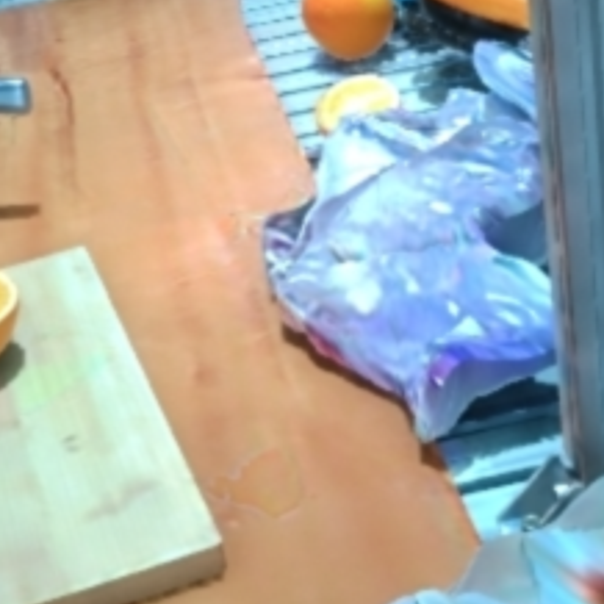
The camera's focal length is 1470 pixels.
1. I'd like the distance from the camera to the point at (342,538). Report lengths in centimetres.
69.1 centimeters
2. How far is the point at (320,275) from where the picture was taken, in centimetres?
83.3 centimeters
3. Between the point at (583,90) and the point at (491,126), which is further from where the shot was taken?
The point at (491,126)
